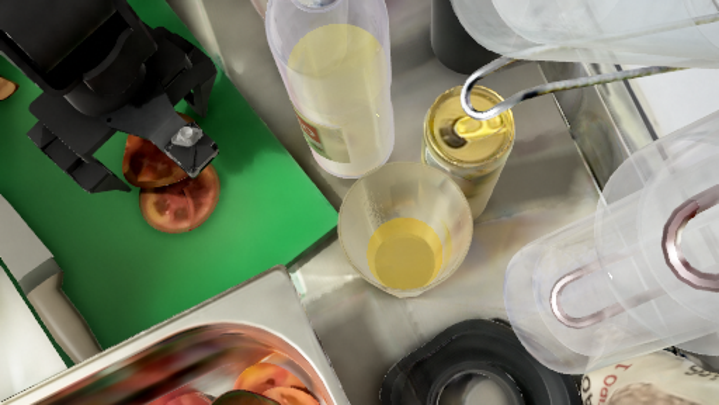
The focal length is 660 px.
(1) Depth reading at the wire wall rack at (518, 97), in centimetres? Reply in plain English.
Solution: The distance between the camera and the wire wall rack at (518, 97) comes out to 23.8 cm.
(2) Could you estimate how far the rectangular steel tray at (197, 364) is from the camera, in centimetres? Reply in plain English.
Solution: The camera sees the rectangular steel tray at (197, 364) at a depth of 52.0 cm.
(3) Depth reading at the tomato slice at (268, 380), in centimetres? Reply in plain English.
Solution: The tomato slice at (268, 380) is at a depth of 52.3 cm.
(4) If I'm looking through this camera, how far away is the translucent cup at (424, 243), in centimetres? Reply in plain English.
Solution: The camera is separated from the translucent cup at (424, 243) by 50.1 cm.
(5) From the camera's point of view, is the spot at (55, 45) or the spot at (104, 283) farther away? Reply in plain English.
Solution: As for the spot at (104, 283) and the spot at (55, 45), the farther away is the spot at (104, 283).
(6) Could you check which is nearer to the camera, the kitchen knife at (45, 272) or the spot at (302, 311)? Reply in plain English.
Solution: Comparing how far the kitchen knife at (45, 272) and the spot at (302, 311) are from the camera, the nearer is the spot at (302, 311).
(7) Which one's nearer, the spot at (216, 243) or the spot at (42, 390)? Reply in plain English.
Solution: Looking at the spot at (216, 243) and the spot at (42, 390), the camera sits closer to the spot at (42, 390).
